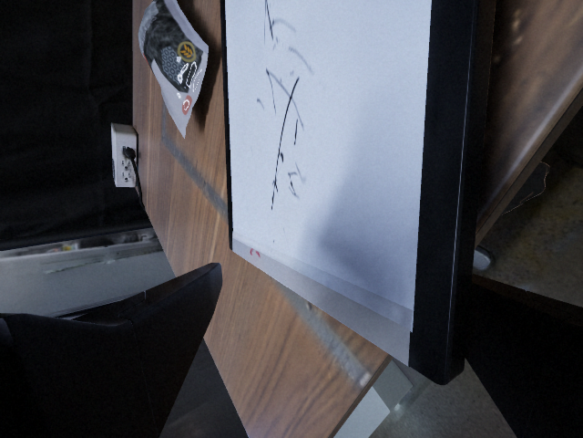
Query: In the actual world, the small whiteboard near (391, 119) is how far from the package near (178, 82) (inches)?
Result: That's roughly 10.5in.
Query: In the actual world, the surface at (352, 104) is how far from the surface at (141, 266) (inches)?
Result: That's roughly 74.0in.
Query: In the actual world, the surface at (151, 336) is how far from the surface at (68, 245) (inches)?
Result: That's roughly 67.1in.
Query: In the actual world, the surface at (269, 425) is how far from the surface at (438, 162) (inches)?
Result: That's roughly 11.4in.
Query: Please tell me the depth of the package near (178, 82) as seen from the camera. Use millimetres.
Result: Close to 271mm.
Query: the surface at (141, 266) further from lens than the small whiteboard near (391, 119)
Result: Yes.
